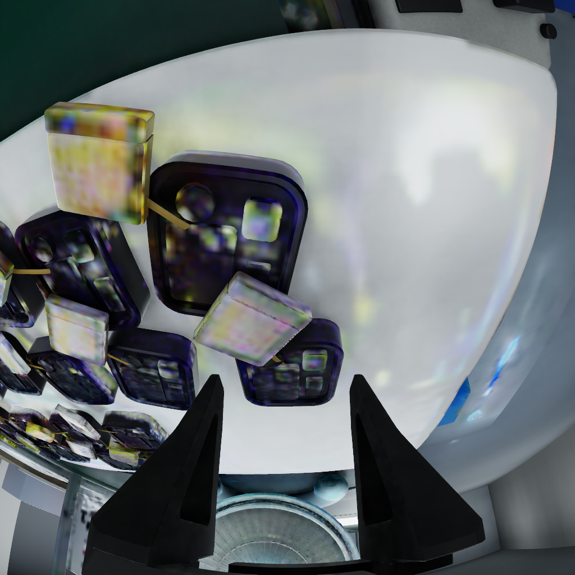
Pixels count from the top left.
relative depth the spot at (333, 233) wrt the spot at (352, 122) ... 21 mm.
the spot at (219, 498) camera depth ... 307 mm.
more remote of the spot at (552, 262) and the spot at (439, 306) ... The spot at (552, 262).
distance camera to the spot at (261, 307) ... 77 mm.
true distance the spot at (333, 233) to the spot at (352, 122) ... 33 mm.
the spot at (413, 6) range from camera ... 344 mm.
distance the spot at (439, 306) to the spot at (261, 307) ... 72 mm.
